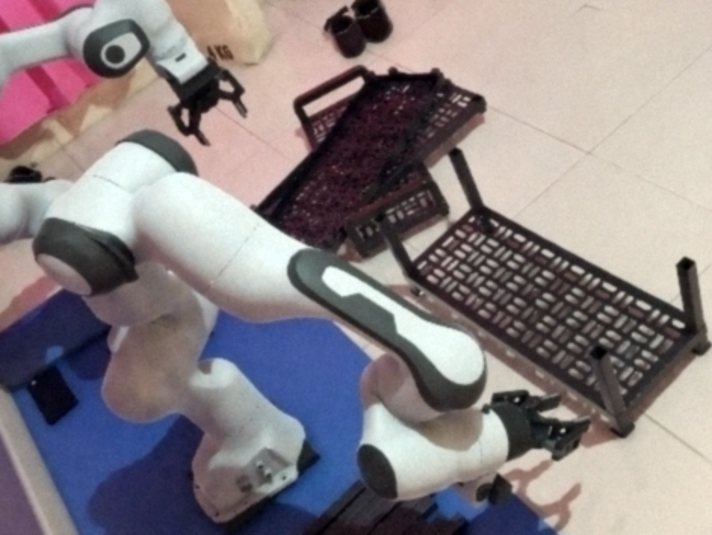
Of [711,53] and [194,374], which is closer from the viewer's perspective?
[194,374]

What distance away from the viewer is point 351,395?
1.491 metres

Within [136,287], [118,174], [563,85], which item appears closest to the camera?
[118,174]

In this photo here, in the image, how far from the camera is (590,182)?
161.1cm

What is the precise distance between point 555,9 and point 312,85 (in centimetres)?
68.7

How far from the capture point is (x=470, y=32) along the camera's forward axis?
2155mm

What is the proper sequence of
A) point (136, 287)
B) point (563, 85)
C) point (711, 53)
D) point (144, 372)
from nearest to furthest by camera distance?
point (136, 287), point (144, 372), point (711, 53), point (563, 85)

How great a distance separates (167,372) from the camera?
3.861 feet

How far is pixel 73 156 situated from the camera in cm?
257.9

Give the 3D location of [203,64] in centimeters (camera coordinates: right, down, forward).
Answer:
(-26.5, -35.6, 148.8)

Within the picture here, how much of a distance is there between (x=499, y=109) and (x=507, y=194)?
0.965ft

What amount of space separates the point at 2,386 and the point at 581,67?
4.983ft

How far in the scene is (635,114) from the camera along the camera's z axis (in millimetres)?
1690

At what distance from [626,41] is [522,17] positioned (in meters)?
0.334

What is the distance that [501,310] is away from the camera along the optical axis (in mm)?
1410

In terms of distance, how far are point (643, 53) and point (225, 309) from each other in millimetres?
1313

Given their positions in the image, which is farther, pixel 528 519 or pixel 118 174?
pixel 528 519

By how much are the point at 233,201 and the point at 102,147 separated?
1775mm

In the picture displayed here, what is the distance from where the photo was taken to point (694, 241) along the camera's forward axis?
140.5 cm

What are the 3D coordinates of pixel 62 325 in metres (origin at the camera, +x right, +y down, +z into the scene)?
(-0.666, 0.137, 1.919)

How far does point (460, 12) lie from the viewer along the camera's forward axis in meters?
2.242

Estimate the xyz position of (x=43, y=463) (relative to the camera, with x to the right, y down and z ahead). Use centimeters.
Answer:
(-64.1, 40.6, 171.2)
